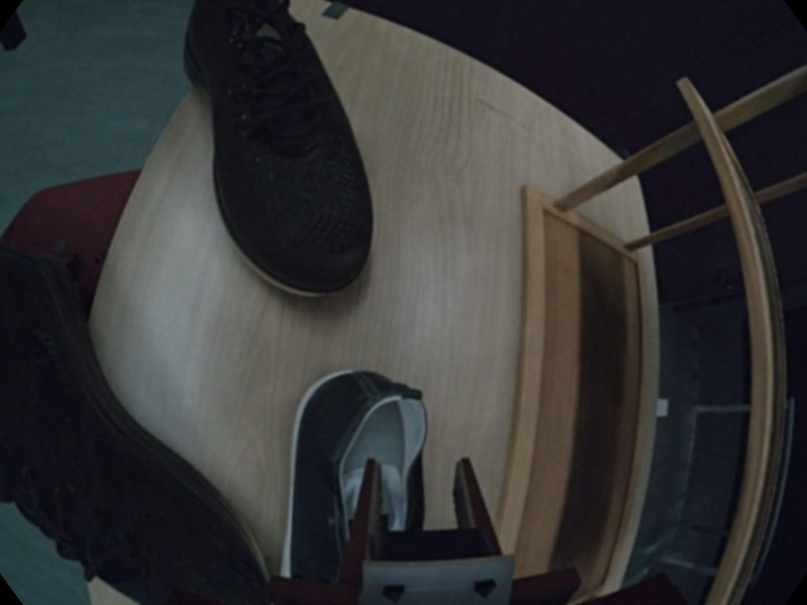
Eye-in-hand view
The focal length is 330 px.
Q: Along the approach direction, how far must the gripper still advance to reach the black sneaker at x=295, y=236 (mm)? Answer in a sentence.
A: The forward distance from the fingertips along the approach axis to the black sneaker at x=295, y=236 is 48 mm.
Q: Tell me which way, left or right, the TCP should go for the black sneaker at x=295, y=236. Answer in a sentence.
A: Relative to the gripper, the black sneaker at x=295, y=236 is on the left.
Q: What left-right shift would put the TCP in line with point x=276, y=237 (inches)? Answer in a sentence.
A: The sideways correction needed to align the end effector with point x=276, y=237 is 2.8 in left.
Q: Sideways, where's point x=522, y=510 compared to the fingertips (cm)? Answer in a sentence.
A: Lining my fingers up with point x=522, y=510 takes a sideways move of 9.2 cm right.
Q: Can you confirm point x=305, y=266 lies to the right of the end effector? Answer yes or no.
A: no
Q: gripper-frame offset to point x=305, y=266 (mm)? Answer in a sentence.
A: In the end effector's own frame, reaching point x=305, y=266 takes a move of 55 mm left, 87 mm up and 49 mm forward.
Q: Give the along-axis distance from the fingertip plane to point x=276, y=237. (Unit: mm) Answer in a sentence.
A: Along the gripper's pointing direction, point x=276, y=237 lies ahead of the fingertips by 48 mm.
